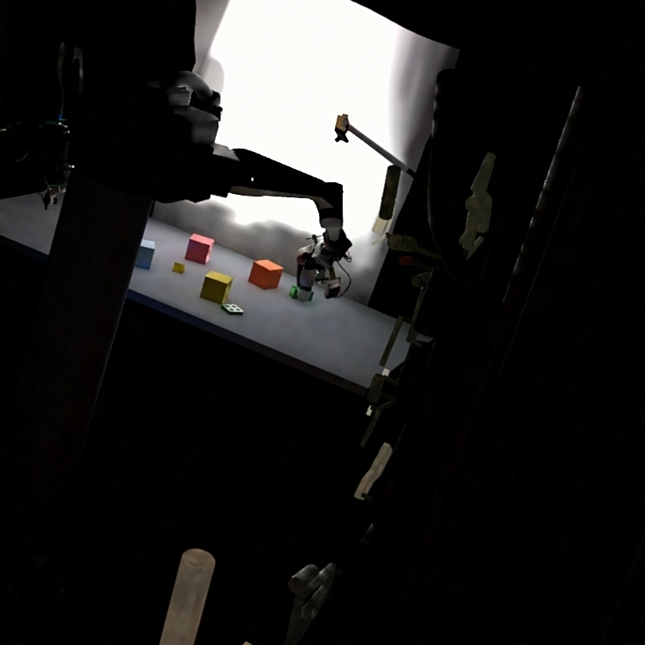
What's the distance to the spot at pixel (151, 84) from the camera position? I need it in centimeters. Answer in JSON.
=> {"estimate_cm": 276}
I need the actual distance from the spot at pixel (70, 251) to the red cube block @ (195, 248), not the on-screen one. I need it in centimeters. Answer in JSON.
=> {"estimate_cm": 76}
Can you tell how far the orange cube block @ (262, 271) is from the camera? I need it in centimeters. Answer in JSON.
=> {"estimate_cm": 348}
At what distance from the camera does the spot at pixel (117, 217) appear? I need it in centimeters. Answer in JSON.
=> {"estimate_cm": 274}
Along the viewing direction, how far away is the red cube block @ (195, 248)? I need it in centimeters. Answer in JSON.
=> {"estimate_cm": 352}
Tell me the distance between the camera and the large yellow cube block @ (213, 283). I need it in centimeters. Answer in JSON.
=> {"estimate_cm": 326}
